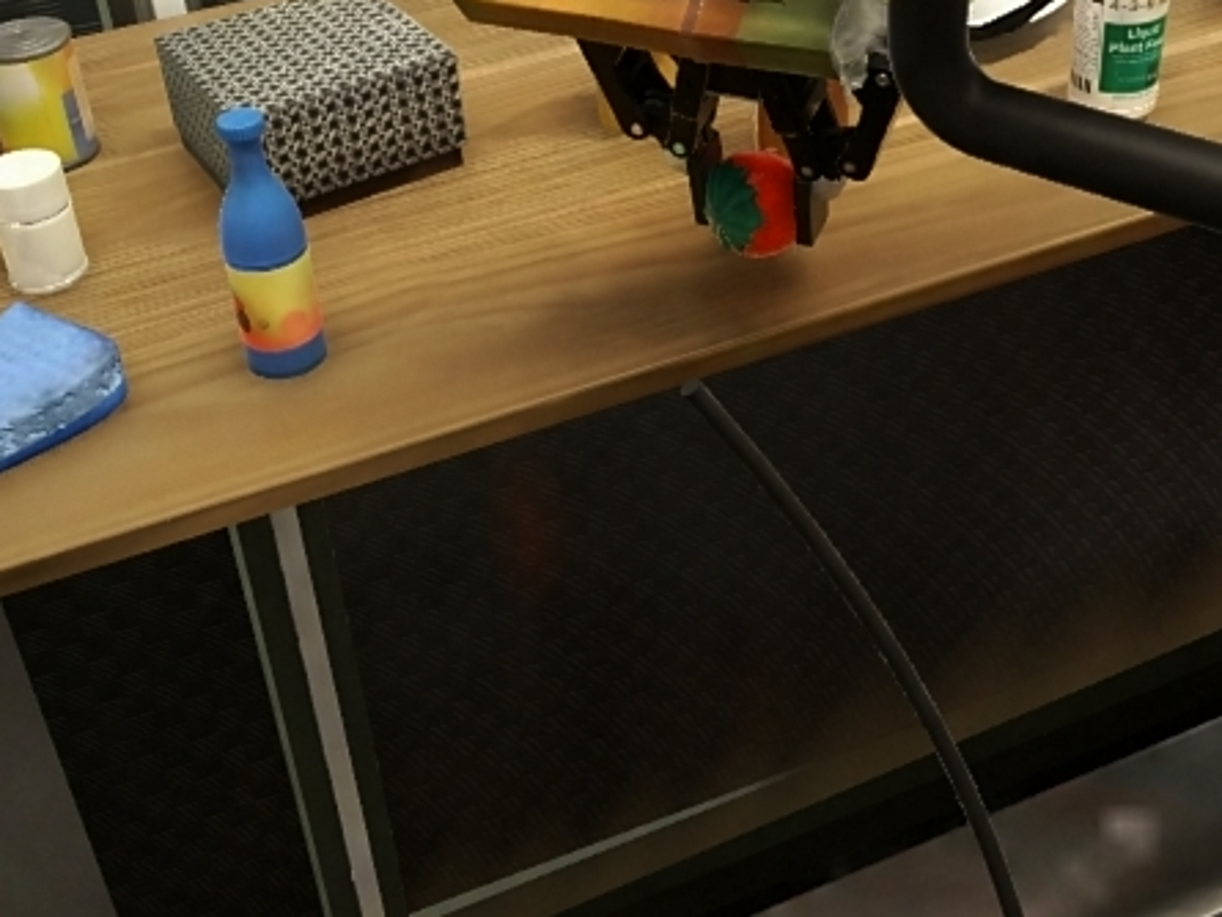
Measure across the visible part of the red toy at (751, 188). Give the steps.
Physical span: about 4.2 cm
Endpoints: (751, 151), (751, 255)
Apparent span = 255 - 151 = 104 px
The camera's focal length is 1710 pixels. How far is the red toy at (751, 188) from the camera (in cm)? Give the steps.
Distance = focal length * physical span / apparent span = 1710 * 4.2 / 104 = 69.1 cm
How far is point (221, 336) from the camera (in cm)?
70.7
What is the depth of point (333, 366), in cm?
68.3
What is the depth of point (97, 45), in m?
0.965
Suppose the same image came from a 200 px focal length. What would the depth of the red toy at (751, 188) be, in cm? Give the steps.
Distance = focal length * physical span / apparent span = 200 * 4.2 / 104 = 8.1 cm
